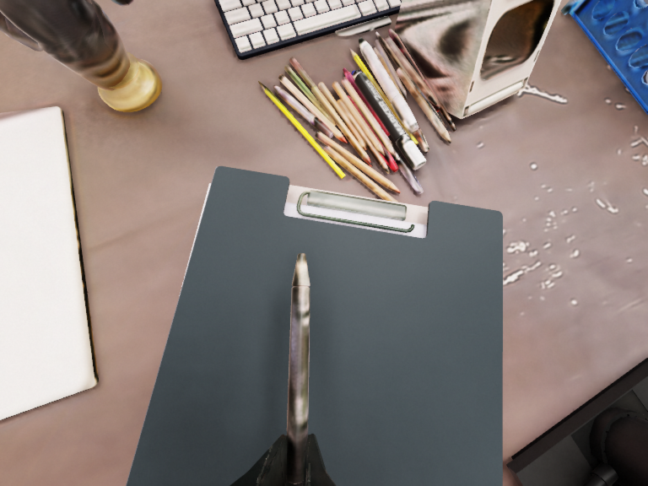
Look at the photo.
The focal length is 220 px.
the thin dark pen at column 385, row 46 side relative to gripper (left/right):
right
tool tip to the green pencil at column 315, row 102:
320 millimetres
the black marker at column 411, row 153 or the white marker at column 393, row 91 closer to end-of-arm tool:
the black marker
approach-axis distance from the gripper tips to the thin dark pen at column 385, row 46:
288 millimetres
